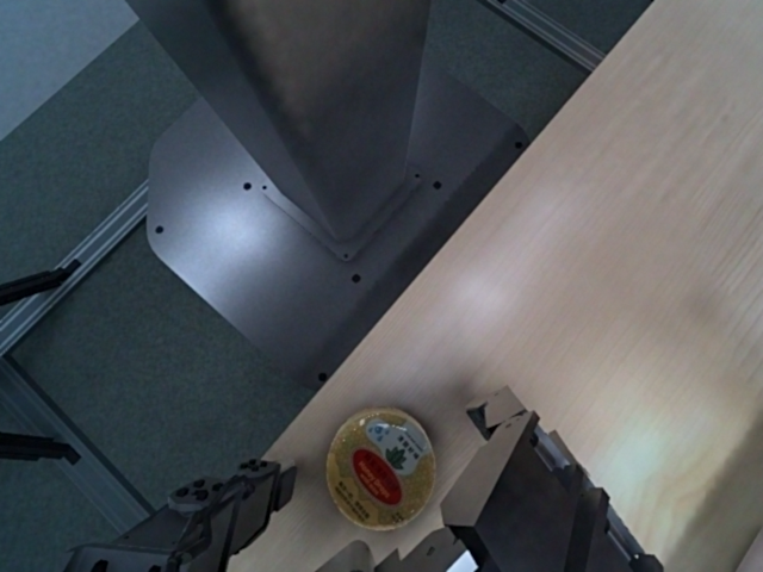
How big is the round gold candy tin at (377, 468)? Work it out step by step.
Real size ≈ 7.1 cm
Endpoints: (326, 468), (435, 468)
Size in pixels = 435 - 326 = 109 px
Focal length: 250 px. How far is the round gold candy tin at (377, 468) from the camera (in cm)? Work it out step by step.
Distance from the camera = focal length × real size / size in pixels = 250 × 7.1 / 109 = 16.3 cm
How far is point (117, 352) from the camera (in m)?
0.746
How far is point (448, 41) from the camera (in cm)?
88.1
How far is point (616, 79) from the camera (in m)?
0.219
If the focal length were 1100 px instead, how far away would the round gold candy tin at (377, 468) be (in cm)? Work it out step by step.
Distance from the camera = focal length × real size / size in pixels = 1100 × 7.1 / 109 = 71.7 cm
